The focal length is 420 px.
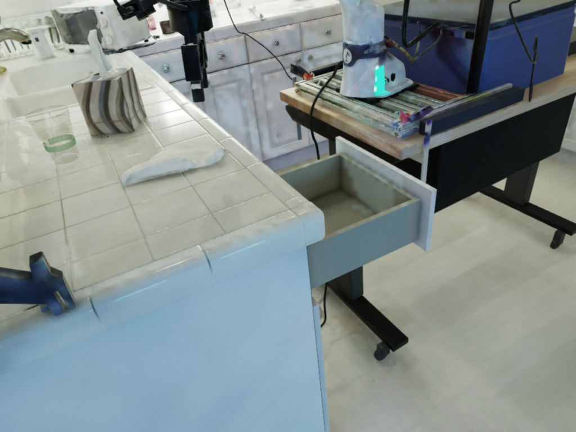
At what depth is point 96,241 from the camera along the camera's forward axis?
0.654m

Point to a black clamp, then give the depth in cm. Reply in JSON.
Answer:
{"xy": [30, 287], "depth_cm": 48.9}

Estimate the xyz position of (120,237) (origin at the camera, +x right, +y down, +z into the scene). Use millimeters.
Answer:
(-264, 33, 658)

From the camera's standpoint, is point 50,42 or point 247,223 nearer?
point 247,223

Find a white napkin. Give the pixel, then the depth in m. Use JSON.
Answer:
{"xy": [188, 155], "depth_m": 0.878}

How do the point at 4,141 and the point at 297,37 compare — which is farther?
the point at 297,37

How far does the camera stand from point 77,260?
61.9 centimetres

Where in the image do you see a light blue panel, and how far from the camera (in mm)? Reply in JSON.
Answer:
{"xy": [323, 382], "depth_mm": 906}

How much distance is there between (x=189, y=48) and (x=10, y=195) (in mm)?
466

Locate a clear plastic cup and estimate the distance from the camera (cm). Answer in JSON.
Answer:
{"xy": [52, 136], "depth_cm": 87.4}

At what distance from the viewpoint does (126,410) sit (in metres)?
0.667

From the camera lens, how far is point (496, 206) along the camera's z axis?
7.131ft

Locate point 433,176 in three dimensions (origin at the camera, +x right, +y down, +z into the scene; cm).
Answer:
(47.1, -12.6, 134.3)

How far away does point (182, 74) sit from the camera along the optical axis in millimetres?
2169

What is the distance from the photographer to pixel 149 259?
0.603m

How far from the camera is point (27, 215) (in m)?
0.745

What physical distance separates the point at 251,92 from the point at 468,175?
1403mm

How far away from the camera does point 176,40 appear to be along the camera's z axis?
81.16 inches

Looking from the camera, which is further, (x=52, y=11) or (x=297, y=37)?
(x=297, y=37)

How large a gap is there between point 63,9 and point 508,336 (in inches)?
90.25

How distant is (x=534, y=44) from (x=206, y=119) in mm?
824

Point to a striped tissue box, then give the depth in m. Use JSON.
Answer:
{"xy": [110, 107], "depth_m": 0.999}
